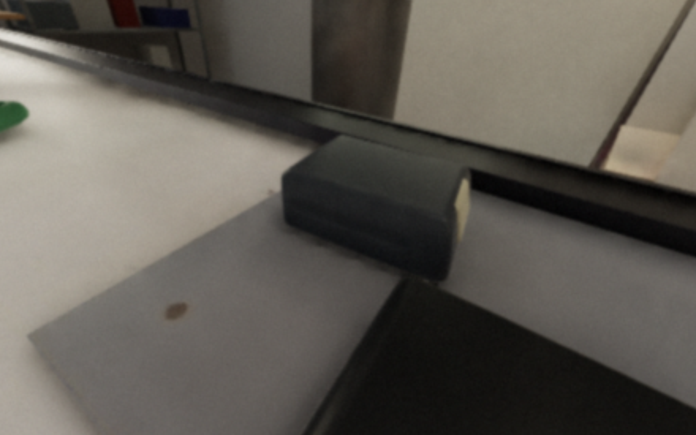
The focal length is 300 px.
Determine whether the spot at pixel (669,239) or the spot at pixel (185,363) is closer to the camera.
the spot at pixel (185,363)
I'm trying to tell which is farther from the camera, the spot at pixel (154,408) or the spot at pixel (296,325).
the spot at pixel (296,325)
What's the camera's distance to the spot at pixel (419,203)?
11.8 cm
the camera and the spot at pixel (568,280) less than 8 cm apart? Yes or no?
no
